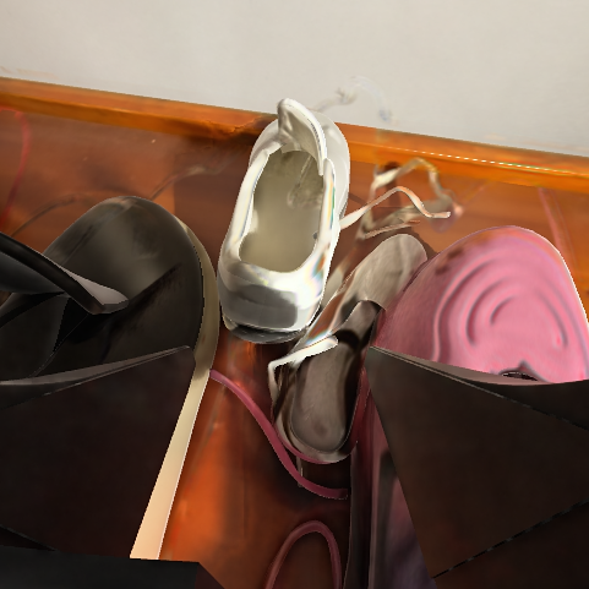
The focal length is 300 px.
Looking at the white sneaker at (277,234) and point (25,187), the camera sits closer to the white sneaker at (277,234).
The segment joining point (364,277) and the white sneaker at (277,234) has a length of 76 millimetres.
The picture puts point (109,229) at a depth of 188 millimetres.
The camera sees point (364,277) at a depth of 208 millimetres.
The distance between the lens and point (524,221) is 286 millimetres.
